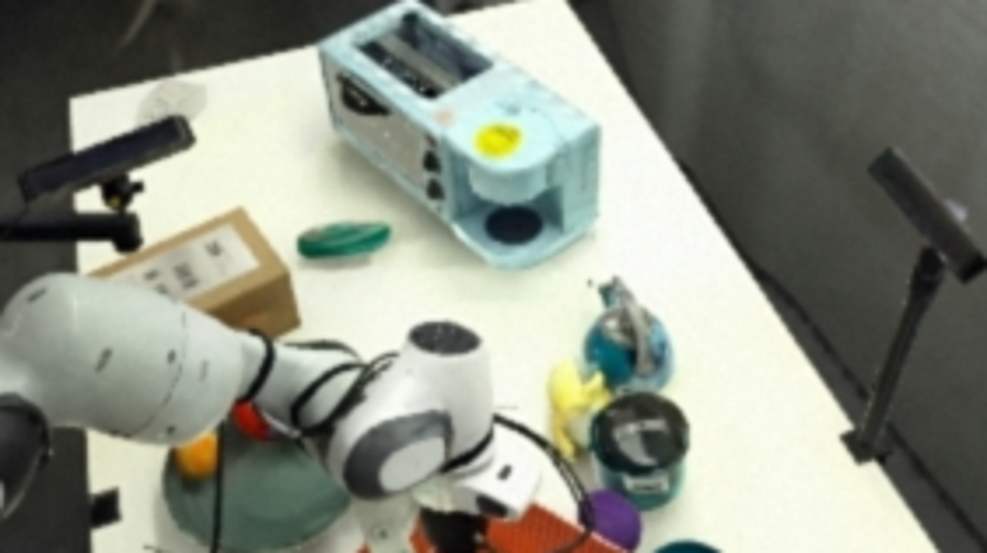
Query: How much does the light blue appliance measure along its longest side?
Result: Approx. 0.50 metres.
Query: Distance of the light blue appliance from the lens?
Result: Approx. 1.66 metres.
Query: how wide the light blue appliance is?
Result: Approx. 0.25 metres.
